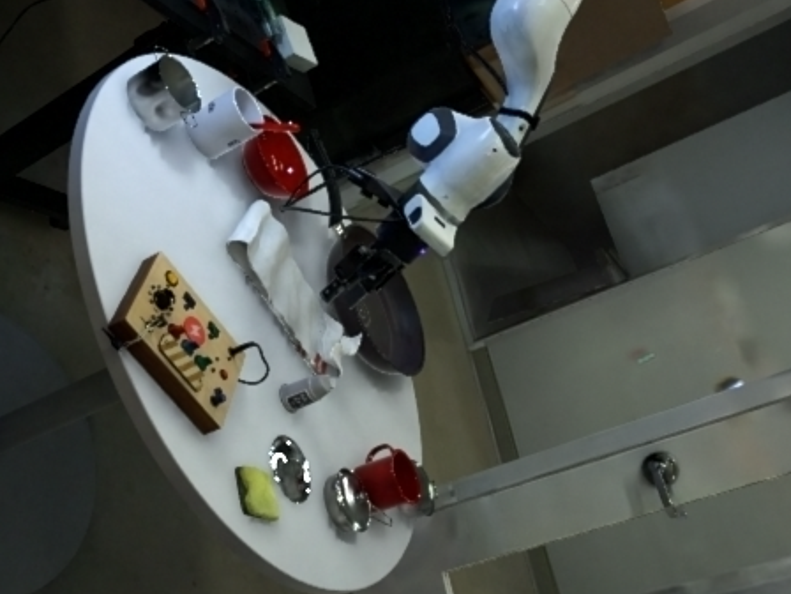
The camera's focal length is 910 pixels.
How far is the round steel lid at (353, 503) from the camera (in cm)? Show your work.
Actual size ≈ 9.8 cm
Edges: (342, 468), (363, 532)
Size in the image = √((363 − 342)² + (532 − 468)²) = 67 px
Depth = focal length × actual size / size in the image = 910 × 9.8 / 67 = 133.1 cm
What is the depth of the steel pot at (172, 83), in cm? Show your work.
Actual size ≈ 9.4 cm
Edges: (138, 72), (188, 114)
Size in the image = √((188 − 138)² + (114 − 72)²) = 65 px
Depth = focal length × actual size / size in the image = 910 × 9.4 / 65 = 131.6 cm
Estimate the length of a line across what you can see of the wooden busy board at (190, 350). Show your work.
Actual size ≈ 19.7 cm
Edges: (127, 290), (233, 392)
Size in the image = √((233 − 127)² + (392 − 290)²) = 147 px
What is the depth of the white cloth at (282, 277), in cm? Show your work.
Actual size ≈ 28.3 cm
Edges: (241, 219), (340, 358)
Size in the image = √((340 − 241)² + (358 − 219)²) = 171 px
Depth = focal length × actual size / size in the image = 910 × 28.3 / 171 = 150.6 cm
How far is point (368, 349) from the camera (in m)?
1.616
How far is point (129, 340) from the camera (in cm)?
107.9
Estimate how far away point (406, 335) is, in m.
1.841
